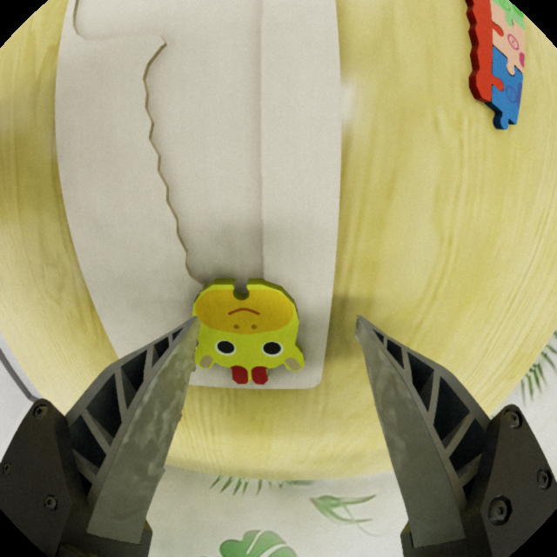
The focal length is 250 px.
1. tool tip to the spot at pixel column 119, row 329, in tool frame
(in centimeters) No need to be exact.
Left by 10 centimetres, then down by 2 centimetres, then forward by 2 centimetres
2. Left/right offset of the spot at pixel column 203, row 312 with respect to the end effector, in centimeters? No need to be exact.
Left by 4 centimetres
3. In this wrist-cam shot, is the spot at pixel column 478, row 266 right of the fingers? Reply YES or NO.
YES
